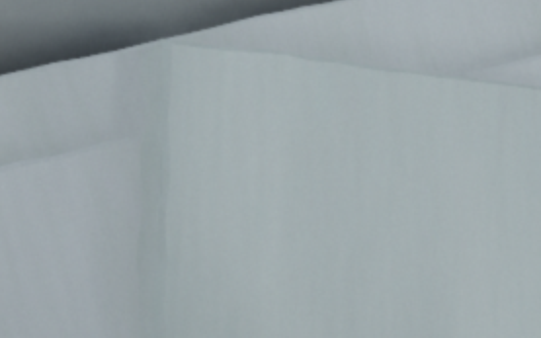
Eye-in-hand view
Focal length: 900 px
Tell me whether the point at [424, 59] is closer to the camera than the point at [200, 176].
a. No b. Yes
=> a.
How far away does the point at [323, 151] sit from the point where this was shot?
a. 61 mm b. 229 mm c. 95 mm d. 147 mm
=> d.
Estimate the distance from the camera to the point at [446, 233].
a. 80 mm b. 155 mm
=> b.
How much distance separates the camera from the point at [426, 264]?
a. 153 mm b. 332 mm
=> a.
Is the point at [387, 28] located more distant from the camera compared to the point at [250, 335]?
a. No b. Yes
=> b.
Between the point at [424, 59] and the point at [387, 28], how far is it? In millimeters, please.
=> 10 mm
